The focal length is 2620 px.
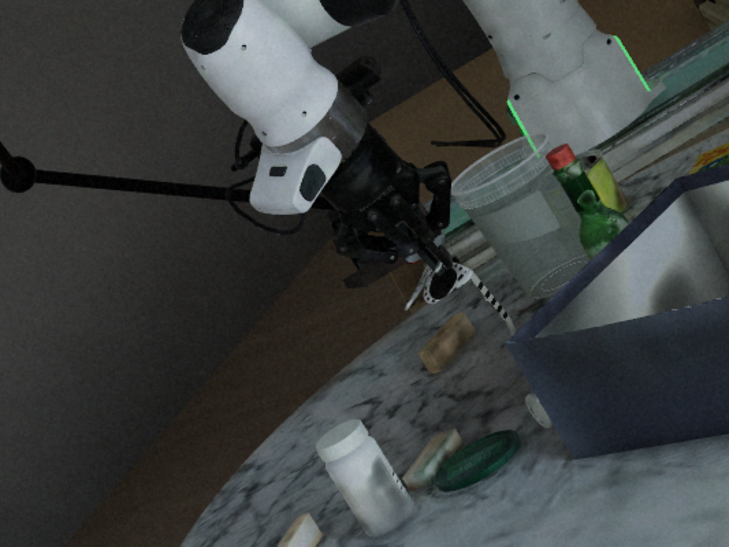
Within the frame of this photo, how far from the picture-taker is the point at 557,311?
2.194 meters

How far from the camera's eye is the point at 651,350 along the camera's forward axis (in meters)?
2.041

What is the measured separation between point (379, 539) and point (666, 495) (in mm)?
343

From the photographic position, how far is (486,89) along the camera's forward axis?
377.1cm

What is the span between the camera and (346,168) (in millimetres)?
2328

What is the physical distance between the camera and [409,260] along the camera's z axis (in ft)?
7.983

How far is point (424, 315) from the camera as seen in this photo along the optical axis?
2.803 metres

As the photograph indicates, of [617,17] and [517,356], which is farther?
[617,17]

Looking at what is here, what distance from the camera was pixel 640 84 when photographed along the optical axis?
3001 mm

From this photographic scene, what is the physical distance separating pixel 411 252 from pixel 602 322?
25.9cm

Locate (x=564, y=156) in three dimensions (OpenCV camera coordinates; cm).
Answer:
(18.0, -10.5, 236.2)

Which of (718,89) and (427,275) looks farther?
(718,89)

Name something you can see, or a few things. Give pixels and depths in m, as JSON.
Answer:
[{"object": "white pill bottle", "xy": [386, 501], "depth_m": 2.256}, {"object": "wooden block", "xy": [460, 324], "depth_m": 2.633}, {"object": "green bottle", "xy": [583, 193], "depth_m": 2.370}, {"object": "green round lid", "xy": [469, 465], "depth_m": 2.291}]

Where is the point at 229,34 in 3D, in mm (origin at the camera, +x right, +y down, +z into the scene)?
(-115, -203, 2233)

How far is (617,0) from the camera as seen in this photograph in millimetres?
3824

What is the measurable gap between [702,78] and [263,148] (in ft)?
2.805

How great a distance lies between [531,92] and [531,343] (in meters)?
0.891

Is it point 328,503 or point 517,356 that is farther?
point 328,503
